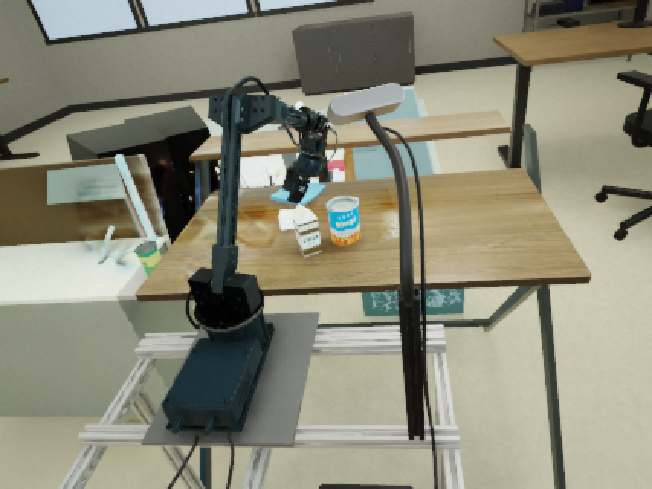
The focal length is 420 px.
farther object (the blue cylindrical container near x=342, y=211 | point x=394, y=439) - the blue cylindrical container near x=342, y=211
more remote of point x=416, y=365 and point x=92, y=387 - point x=92, y=387
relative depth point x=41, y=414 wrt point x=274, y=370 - 36.6 inches
